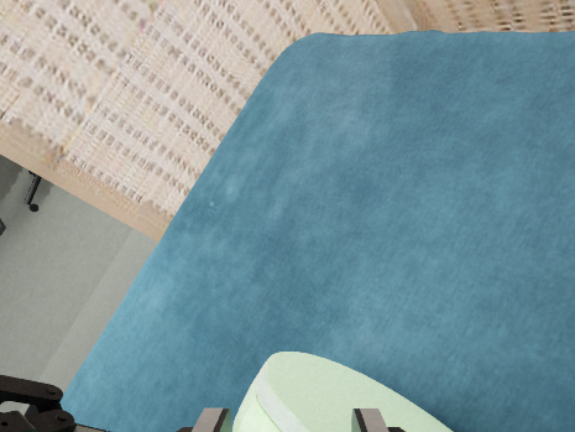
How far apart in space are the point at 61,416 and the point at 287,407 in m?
0.105

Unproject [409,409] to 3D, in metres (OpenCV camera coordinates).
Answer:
(0.072, 0.115, 0.275)

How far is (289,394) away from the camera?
0.206 m

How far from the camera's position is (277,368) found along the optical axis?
23.1cm

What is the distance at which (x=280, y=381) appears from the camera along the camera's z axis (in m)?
0.216

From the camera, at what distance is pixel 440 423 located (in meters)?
0.277

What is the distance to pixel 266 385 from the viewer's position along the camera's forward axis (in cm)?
20.6

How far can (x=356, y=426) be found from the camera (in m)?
0.118

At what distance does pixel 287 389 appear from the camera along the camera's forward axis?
0.692 feet

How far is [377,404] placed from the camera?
0.254m

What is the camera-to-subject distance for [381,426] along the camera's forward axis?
0.113 metres

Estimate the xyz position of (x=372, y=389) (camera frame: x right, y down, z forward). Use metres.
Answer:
(0.050, 0.103, 0.275)

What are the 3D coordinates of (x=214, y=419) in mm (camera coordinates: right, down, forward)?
(-18, 51, 118)
